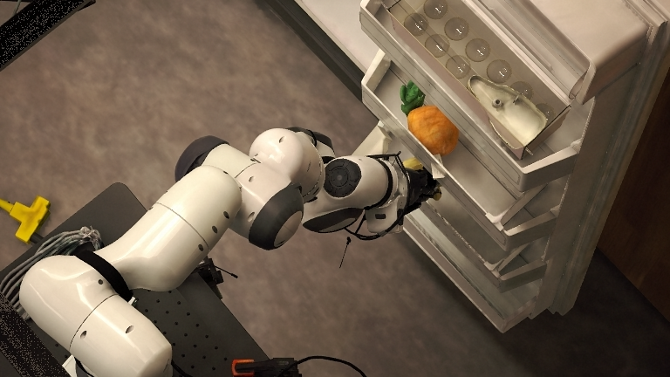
Say whether the spot at (x=641, y=224) sits closer to the lens than the tied grey cable located at (x=92, y=236) does. (yes/no) -> no
Say whether the spot at (x=130, y=246) sits closer to the lens than the spot at (x=108, y=161) does. (yes/no) -> yes
Work out how far the spot at (x=238, y=202) is from the camera's viewpoint. No need to be exact. -> 2.6 metres
Tell me the distance between the camera and the spot at (x=226, y=211). No need to be exact. -> 2.6 metres
